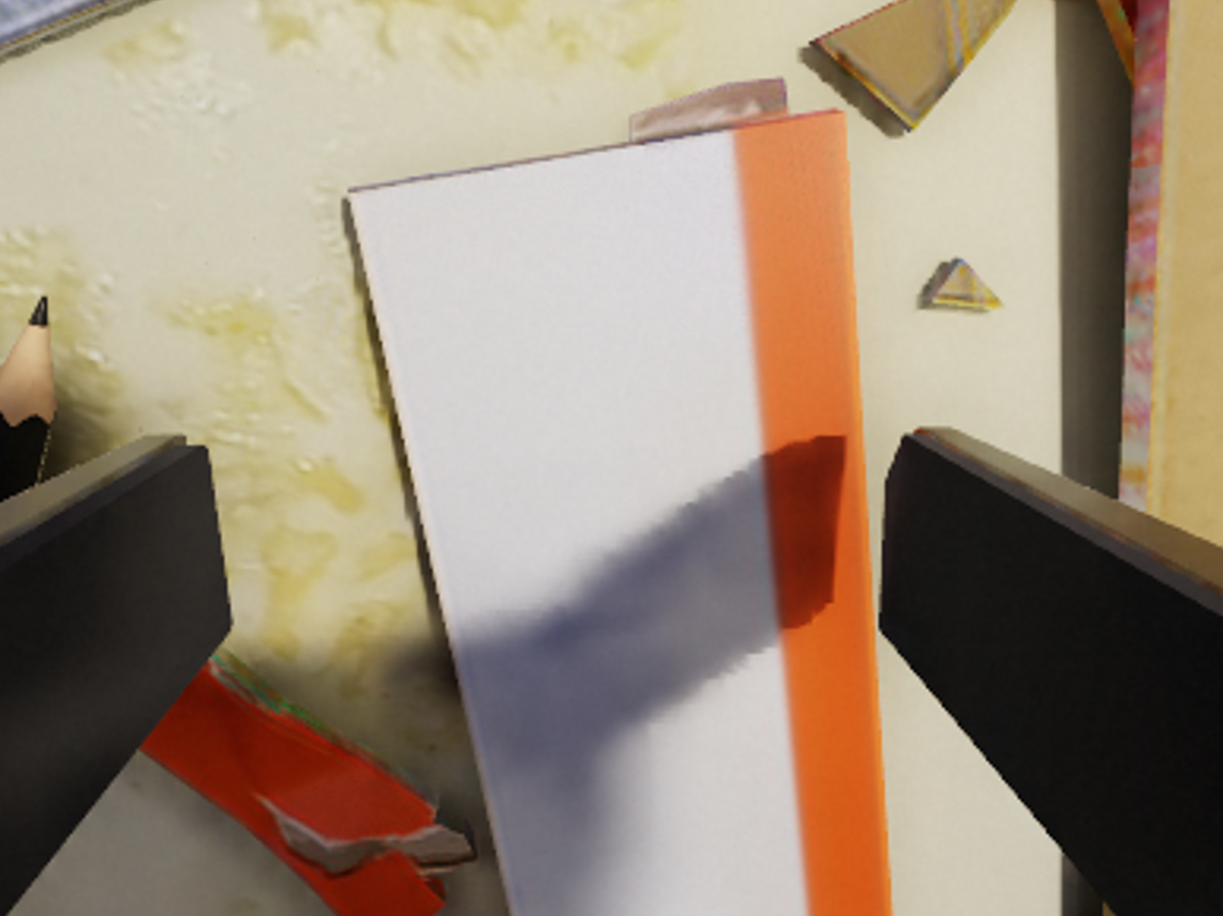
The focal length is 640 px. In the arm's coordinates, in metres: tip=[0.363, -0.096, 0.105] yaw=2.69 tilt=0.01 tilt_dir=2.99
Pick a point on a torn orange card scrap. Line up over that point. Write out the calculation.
Torn orange card scrap: pixel (314, 825)
Where the gripper would land: (553, 493)
Offset right in the picture ~ -0.036 m
Offset up in the picture ~ -0.053 m
Picture right, in the arm's axes = (cos(yaw), sin(yaw)) = (cos(2.69), sin(2.69)) = (-0.900, 0.436)
Picture up, in the arm's axes = (-sin(yaw), cos(yaw)) = (-0.436, -0.900)
Move = offset right * picture right + offset up * picture up = -0.036 * (-0.900, 0.436) + (-0.053) * (-0.436, -0.900) = (0.056, 0.032) m
New position = tip + move = (0.363, -0.096) + (0.056, 0.032) = (0.419, -0.064) m
Length of the move = sqrt(0.056**2 + 0.032**2) = 0.064 m
Lined up to begin with (within 0.02 m)? 0.064 >= 0.02, so no
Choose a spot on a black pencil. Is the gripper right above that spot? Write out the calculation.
Black pencil: pixel (30, 367)
Where the gripper would land: (553, 493)
Offset right in the picture ~ -0.063 m
Offset up in the picture ~ 0.017 m
Picture right, in the arm's axes = (cos(yaw), sin(yaw)) = (cos(2.69), sin(2.69)) = (-0.900, 0.436)
Picture up, in the arm's axes = (-sin(yaw), cos(yaw)) = (-0.436, -0.900)
Move = offset right * picture right + offset up * picture up = -0.063 * (-0.900, 0.436) + 0.017 * (-0.436, -0.900) = (0.049, -0.043) m
New position = tip + move = (0.363, -0.096) + (0.049, -0.043) = (0.412, -0.139) m
Length of the move = sqrt(0.049**2 + (-0.043)**2) = 0.065 m
Lined up (within 0.02 m)? 0.065 >= 0.02, so no
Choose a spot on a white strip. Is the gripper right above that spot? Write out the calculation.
White strip: pixel (706, 434)
Where the gripper would land: (553, 493)
Offset right in the picture ~ 0.019 m
Offset up in the picture ~ 0.008 m
Picture right, in the arm's axes = (cos(yaw), sin(yaw)) = (cos(2.69), sin(2.69)) = (-0.900, 0.436)
Picture up, in the arm's axes = (-sin(yaw), cos(yaw)) = (-0.436, -0.900)
Move = offset right * picture right + offset up * picture up = 0.019 * (-0.900, 0.436) + 0.008 * (-0.436, -0.900) = (-0.021, 0.001) m
New position = tip + move = (0.363, -0.096) + (-0.021, 0.001) = (0.342, -0.095) m
Length of the move = sqrt((-0.021)**2 + 0.001**2) = 0.021 m
Lined up (within 0.02 m)? 0.021 >= 0.02, so no
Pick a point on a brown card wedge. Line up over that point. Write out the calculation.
Brown card wedge: pixel (940, 36)
Where the gripper would land: (553, 493)
Offset right in the picture ~ 0.044 m
Offset up in the picture ~ 0.055 m
Picture right, in the arm's axes = (cos(yaw), sin(yaw)) = (cos(2.69), sin(2.69)) = (-0.900, 0.436)
Picture up, in the arm's axes = (-sin(yaw), cos(yaw)) = (-0.436, -0.900)
Move = offset right * picture right + offset up * picture up = 0.044 * (-0.900, 0.436) + 0.055 * (-0.436, -0.900) = (-0.064, -0.030) m
New position = tip + move = (0.363, -0.096) + (-0.064, -0.030) = (0.299, -0.126) m
Length of the move = sqrt((-0.064)**2 + (-0.030)**2) = 0.071 m
Lined up to begin with (within 0.02 m)? 0.071 >= 0.02, so no
